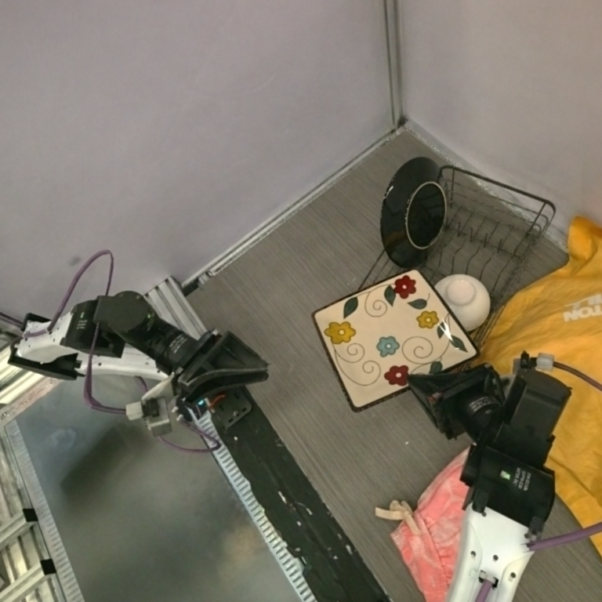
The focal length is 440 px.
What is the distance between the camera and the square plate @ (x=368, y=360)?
From the look of it, the square plate @ (x=368, y=360) is 71.4 centimetres from the camera.

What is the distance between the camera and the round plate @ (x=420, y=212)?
From the look of it, the round plate @ (x=420, y=212) is 87.9 centimetres from the camera.

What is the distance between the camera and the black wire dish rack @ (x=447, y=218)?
From the look of it, the black wire dish rack @ (x=447, y=218) is 91.9 centimetres from the camera.

